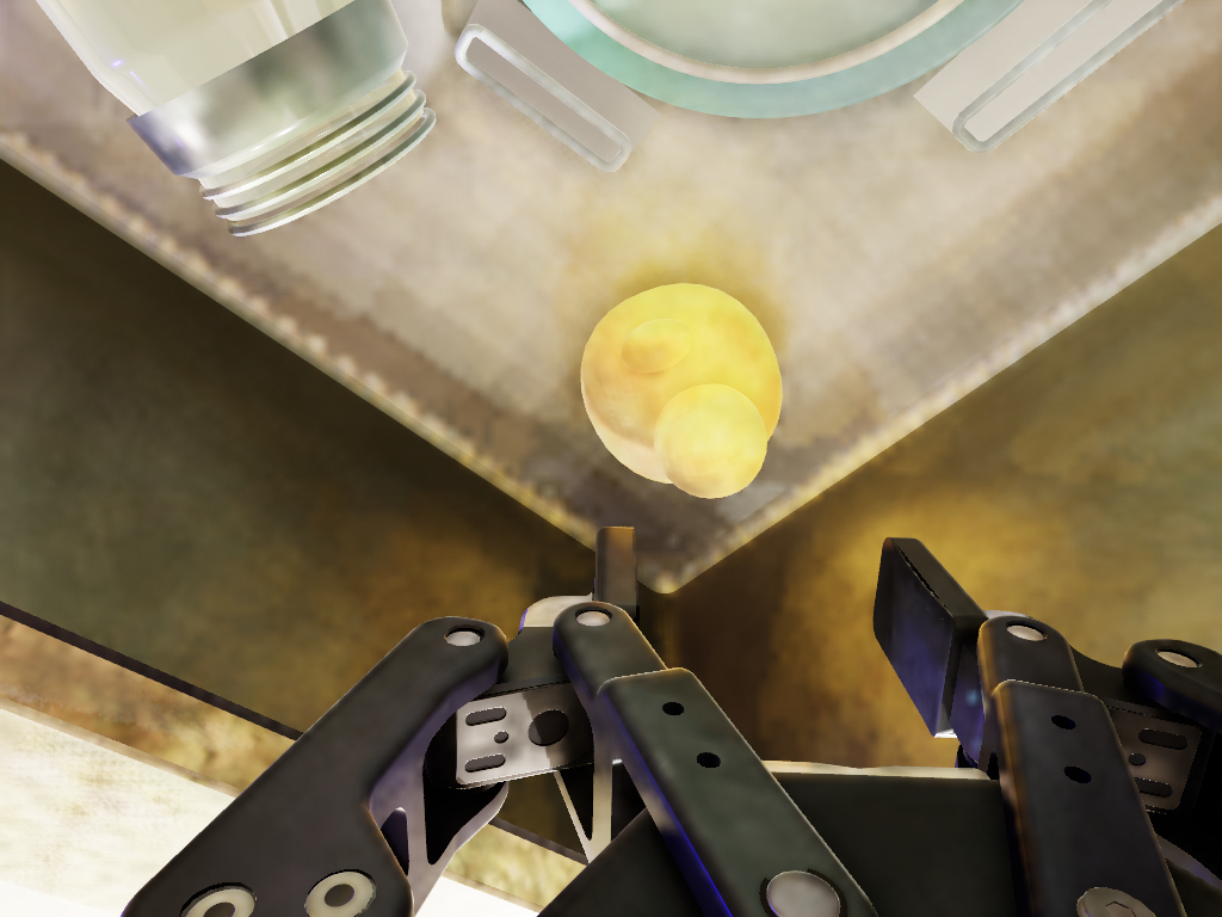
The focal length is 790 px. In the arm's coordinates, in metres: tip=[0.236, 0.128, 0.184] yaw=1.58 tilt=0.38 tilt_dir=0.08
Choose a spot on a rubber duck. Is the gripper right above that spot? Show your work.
Rubber duck: at (695, 399)
Going straight down, the gripper lands at: (707, 335)
Gap right in the picture ≈ -0.004 m
Gap up in the picture ≈ -0.013 m
Picture right, in the arm's axes = (cos(yaw), sin(yaw)) = (cos(1.58), sin(1.58)) = (-0.009, 1.000)
Picture up, in the arm's axes = (-sin(yaw), cos(yaw)) = (-1.000, -0.009)
Move = gap right · picture right + gap up · picture up = -0.004 · (-0.009, 1.000) + (-0.013) · (-1.000, -0.009) = (0.013, -0.004) m
New position = tip + move = (0.236, 0.128) + (0.013, -0.004) = (0.249, 0.124) m
Distance to move = √(0.013² + (-0.004)²) = 0.014 m
Lined up (within 0.02 m)? 0.014 < 0.02, so yes
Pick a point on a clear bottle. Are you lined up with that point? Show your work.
Clear bottle: at (229, 98)
Going straight down, the gripper lands at: (707, 335)
Gap right in the picture ≈ -0.111 m
Gap up in the picture ≈ 0.074 m
Picture right, in the arm's axes = (cos(yaw), sin(yaw)) = (cos(1.58), sin(1.58)) = (-0.009, 1.000)
Picture up, in the arm's axes = (-sin(yaw), cos(yaw)) = (-1.000, -0.009)
Move = gap right · picture right + gap up · picture up = -0.111 · (-0.009, 1.000) + 0.074 · (-1.000, -0.009) = (-0.073, -0.112) m
New position = tip + move = (0.236, 0.128) + (-0.073, -0.112) = (0.163, 0.016) m
Distance to move = √((-0.073)² + (-0.112)²) = 0.134 m
Lined up (within 0.02 m)? 0.134 ≥ 0.02, so no
